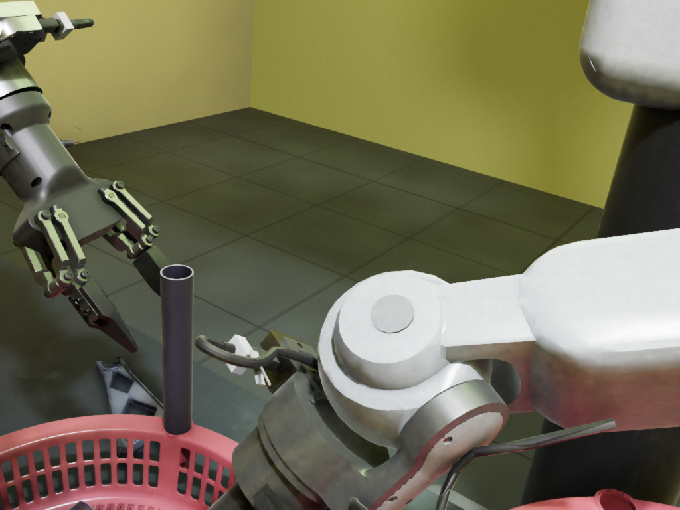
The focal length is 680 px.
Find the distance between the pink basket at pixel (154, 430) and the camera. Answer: 554 millimetres
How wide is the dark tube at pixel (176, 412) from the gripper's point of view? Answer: 23 millimetres
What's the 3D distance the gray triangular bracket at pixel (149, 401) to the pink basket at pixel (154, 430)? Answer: 132 millimetres
